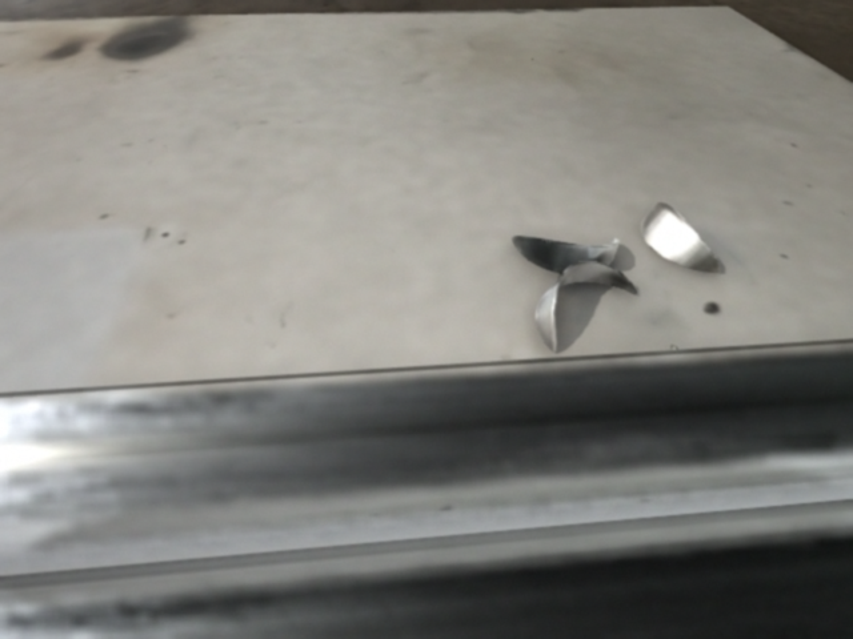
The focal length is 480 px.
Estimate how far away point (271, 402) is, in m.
0.133
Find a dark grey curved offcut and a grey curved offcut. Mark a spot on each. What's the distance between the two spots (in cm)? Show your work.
Dark grey curved offcut: at (553, 260), depth ≈ 24.5 cm
Grey curved offcut: at (601, 272), depth ≈ 23.8 cm
Gap across the image ≈ 2.3 cm
Depth gap = 24.5 − 23.8 = 0.7 cm
Total distance = √(gap across the image² + depth gap²) = √(2.3² + 0.7²) = 2.4 cm
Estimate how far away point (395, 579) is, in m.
0.106
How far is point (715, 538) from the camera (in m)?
0.114
